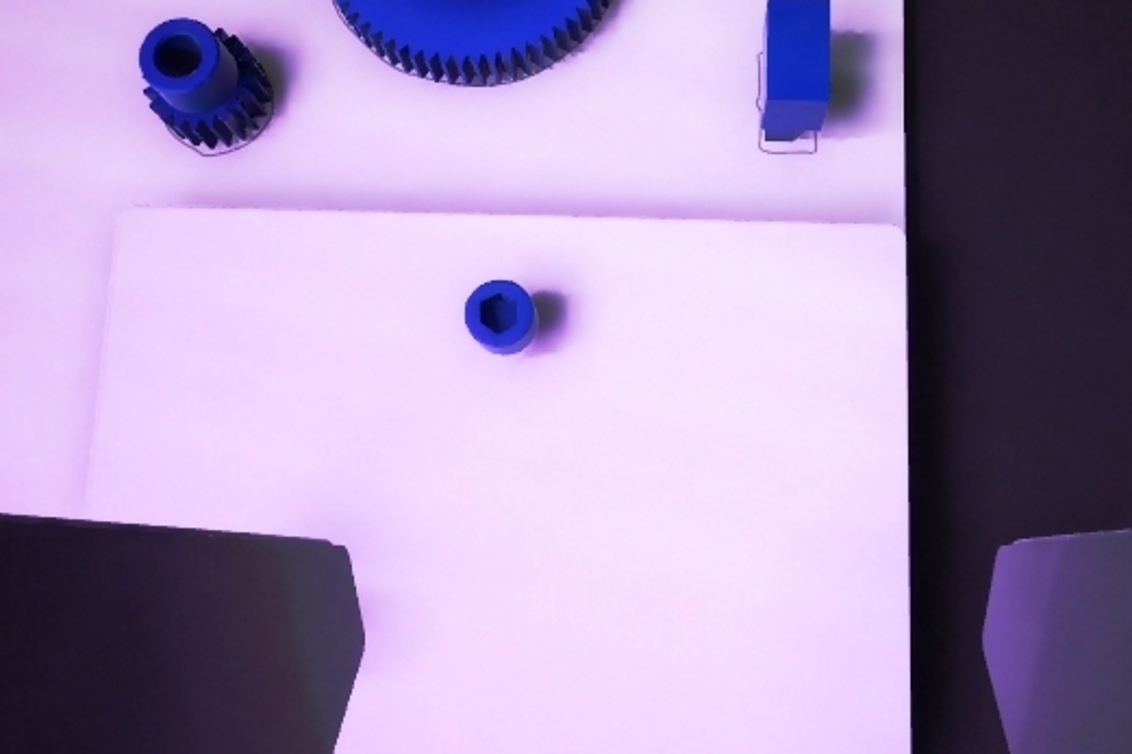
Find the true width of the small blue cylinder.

1.3 centimetres

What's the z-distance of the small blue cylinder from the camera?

22.6 centimetres

